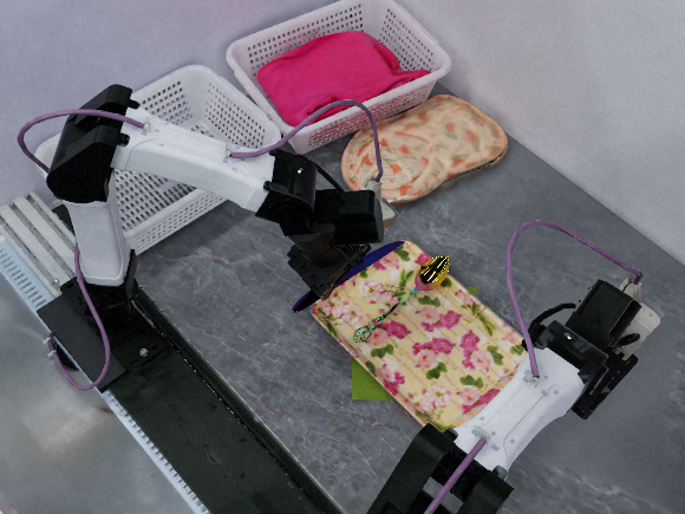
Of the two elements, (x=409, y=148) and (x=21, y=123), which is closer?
(x=21, y=123)

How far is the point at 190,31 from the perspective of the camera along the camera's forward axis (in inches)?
58.67

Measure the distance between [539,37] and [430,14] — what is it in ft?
0.84

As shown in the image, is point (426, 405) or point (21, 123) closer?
point (426, 405)

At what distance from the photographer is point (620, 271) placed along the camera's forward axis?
55.86 inches

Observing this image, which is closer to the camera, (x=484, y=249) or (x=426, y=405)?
(x=426, y=405)

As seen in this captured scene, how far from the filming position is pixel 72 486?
1189 mm

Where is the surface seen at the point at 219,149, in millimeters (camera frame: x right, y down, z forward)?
(-144, -125, 999)

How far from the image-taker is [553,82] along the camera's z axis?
144.9cm

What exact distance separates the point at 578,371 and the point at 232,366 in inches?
23.80

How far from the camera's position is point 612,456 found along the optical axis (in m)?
1.23

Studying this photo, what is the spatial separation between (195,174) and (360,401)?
1.511 ft

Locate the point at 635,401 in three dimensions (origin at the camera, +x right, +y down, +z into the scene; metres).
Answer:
(0.438, 0.215, 1.285)

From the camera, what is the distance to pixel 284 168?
1025 mm

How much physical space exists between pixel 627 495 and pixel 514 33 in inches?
30.03

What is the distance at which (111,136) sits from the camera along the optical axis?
941 millimetres

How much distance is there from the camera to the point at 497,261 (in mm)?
1424
